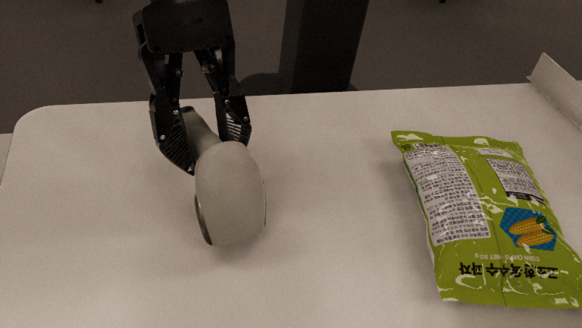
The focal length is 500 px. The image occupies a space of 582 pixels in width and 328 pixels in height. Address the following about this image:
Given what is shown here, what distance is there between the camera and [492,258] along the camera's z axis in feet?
1.56

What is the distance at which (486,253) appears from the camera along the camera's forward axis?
1.565ft

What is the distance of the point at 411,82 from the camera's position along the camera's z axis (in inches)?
85.31

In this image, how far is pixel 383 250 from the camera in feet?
1.71

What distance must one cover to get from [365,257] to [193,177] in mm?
210

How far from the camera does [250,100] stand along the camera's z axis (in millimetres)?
685

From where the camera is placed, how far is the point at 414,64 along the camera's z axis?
2.28 m

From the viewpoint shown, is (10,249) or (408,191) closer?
(10,249)

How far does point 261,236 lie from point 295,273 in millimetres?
55

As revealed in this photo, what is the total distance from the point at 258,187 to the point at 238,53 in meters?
1.79

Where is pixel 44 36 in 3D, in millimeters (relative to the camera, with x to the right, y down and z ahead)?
(-1047, -542, 2129)

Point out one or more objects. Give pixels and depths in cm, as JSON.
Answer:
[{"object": "green snack bag", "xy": [495, 253], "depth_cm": 47.7}, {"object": "gray barcode scanner", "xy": [233, 182], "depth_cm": 46.3}, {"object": "white divider strip", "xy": [561, 87], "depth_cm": 75.5}]

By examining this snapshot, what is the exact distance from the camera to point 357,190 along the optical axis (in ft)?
1.91

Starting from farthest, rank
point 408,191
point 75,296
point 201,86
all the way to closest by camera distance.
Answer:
point 201,86, point 408,191, point 75,296

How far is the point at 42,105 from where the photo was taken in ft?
5.90

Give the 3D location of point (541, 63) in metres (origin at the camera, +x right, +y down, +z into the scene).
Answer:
(0.394, -0.158, 0.789)

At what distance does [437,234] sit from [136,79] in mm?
1705

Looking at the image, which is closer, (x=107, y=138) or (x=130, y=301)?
(x=130, y=301)
